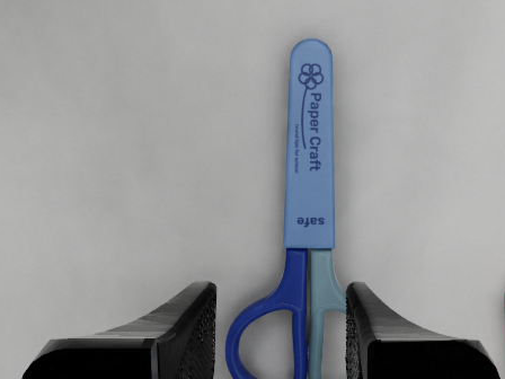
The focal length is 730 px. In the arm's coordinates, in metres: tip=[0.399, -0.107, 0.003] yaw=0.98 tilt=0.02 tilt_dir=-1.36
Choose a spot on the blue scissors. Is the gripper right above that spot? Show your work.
Blue scissors: pixel (311, 362)
Spot straight below the gripper: (288, 265)
Gap right in the image: about 0.008 m
Gap up in the image: about -0.035 m
Image right, in the arm's axes = (cos(yaw), sin(yaw)) = (cos(0.98), sin(0.98)) = (0.557, 0.830)
Image up, in the arm's axes = (-sin(yaw), cos(yaw)) = (-0.830, 0.557)
Move = gap right * image right + gap up * image up = 0.008 * (0.557, 0.830) + (-0.035) * (-0.830, 0.557) = (0.034, -0.013) m
New position = tip + move = (0.399, -0.107) + (0.034, -0.013) = (0.433, -0.120) m
Distance to move = sqrt(0.034^2 + (-0.013)^2) = 0.036 m
Lined up (within 0.02 m)? 0.036 >= 0.02, so no
